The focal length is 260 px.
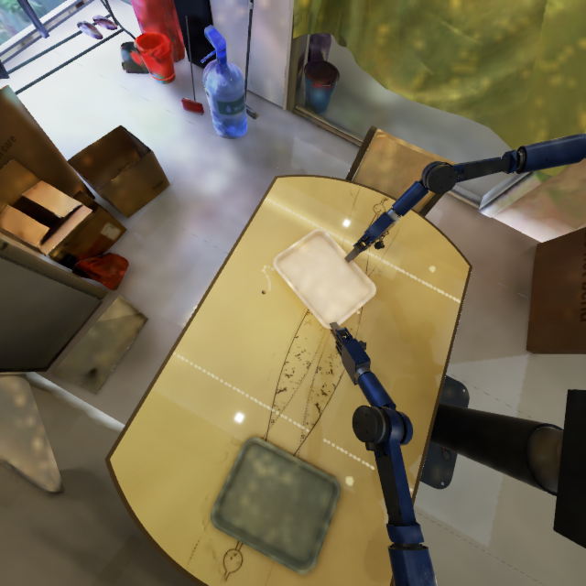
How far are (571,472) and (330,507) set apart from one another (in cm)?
54.8

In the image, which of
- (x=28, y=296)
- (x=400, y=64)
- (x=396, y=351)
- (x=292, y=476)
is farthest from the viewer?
(x=400, y=64)

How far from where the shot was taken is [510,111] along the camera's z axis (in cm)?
144.1

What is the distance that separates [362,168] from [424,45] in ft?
3.142

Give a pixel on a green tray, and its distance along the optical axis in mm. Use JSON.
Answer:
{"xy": [275, 483], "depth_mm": 717}

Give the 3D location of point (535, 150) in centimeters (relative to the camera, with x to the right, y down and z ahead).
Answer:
(53.3, -31.3, 56.5)

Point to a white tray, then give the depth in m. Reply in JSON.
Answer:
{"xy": [341, 288], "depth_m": 0.855}

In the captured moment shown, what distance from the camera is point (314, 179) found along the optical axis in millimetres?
1027

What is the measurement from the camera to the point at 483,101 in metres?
1.464

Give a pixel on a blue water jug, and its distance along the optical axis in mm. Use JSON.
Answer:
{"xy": [221, 92], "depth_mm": 1677}

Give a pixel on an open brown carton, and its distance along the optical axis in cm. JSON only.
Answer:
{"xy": [110, 172], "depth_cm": 170.6}

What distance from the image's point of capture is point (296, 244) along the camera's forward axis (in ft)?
2.850

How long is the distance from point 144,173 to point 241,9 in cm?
124.7

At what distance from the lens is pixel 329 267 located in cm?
87.4

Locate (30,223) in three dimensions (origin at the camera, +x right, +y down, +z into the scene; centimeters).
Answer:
(-129.7, -34.2, 126.8)

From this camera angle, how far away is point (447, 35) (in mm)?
1308

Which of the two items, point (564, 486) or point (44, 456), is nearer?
point (564, 486)

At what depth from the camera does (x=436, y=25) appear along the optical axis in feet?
4.251

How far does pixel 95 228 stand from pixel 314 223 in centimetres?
132.3

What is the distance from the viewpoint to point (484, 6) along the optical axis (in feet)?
3.856

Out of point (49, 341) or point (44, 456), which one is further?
point (49, 341)

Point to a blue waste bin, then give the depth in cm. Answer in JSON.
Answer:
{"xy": [314, 93], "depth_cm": 198.9}
